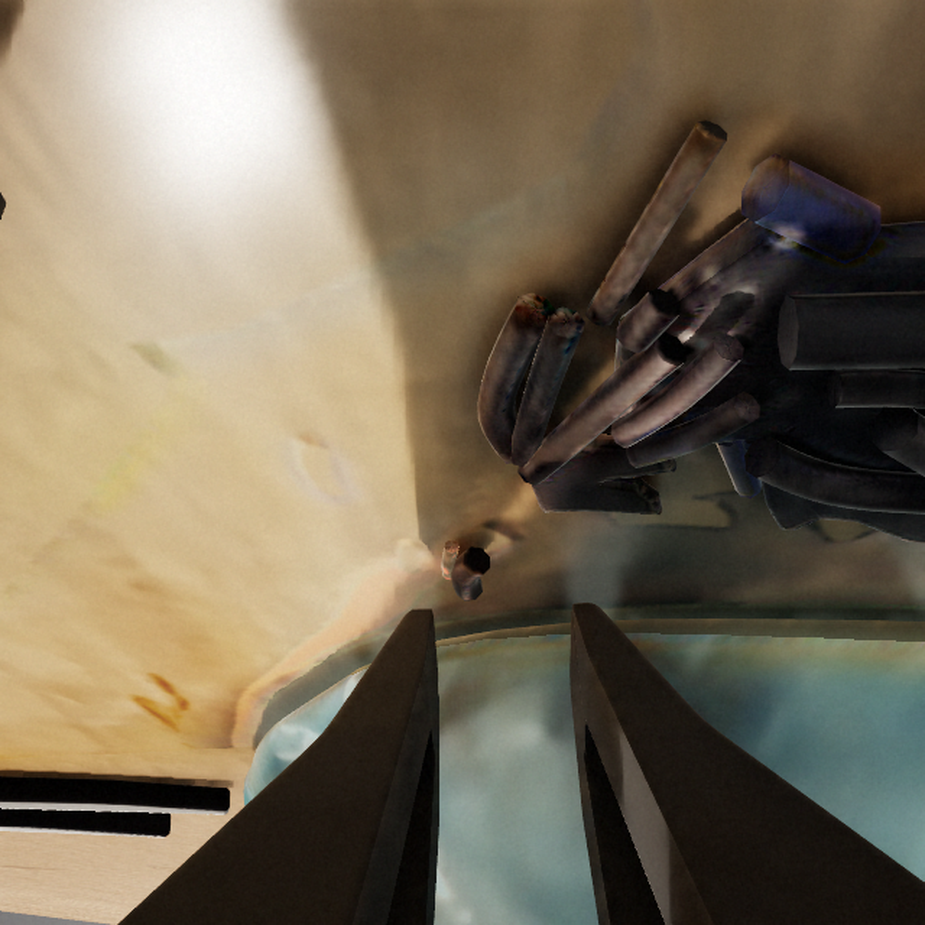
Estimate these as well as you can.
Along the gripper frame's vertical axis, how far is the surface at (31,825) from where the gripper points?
down 129 mm

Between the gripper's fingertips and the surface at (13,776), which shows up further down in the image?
the surface at (13,776)

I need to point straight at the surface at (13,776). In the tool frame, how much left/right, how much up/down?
left 114 mm and down 98 mm

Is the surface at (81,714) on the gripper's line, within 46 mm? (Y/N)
N

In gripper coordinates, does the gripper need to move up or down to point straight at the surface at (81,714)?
down

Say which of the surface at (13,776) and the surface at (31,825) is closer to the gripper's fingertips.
surface at (13,776)

